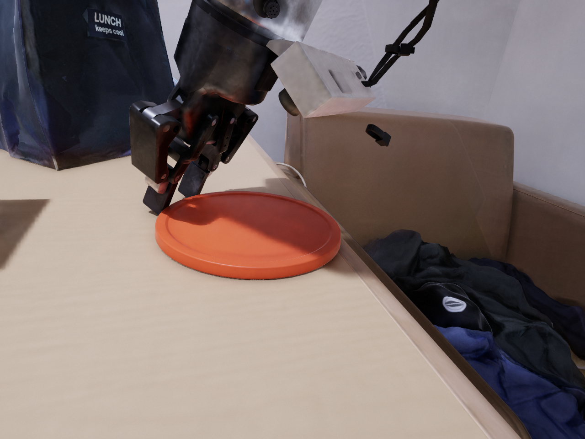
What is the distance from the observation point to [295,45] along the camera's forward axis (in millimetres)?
192

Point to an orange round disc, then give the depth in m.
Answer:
[275,237], 0.285 m

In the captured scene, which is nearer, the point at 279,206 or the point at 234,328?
the point at 234,328

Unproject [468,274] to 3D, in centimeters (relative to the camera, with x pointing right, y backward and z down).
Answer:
(32.0, -63.8, 10.0)

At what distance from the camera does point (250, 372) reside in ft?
0.550

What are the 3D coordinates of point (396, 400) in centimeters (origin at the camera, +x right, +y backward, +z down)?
(4.8, -16.1, 8.3)

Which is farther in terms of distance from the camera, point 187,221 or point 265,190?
point 265,190

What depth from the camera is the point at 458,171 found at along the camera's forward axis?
2.773 ft

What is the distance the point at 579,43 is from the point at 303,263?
995 millimetres

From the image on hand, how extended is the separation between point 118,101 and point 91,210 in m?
0.218

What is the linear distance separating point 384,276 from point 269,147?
613 mm

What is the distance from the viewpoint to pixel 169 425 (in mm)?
139

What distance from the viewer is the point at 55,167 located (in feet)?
1.316

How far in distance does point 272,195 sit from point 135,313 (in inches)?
8.12

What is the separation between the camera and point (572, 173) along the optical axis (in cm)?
85.0

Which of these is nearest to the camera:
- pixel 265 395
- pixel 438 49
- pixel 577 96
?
pixel 265 395

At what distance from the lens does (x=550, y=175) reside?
35.55 inches

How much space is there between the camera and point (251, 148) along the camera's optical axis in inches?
24.40
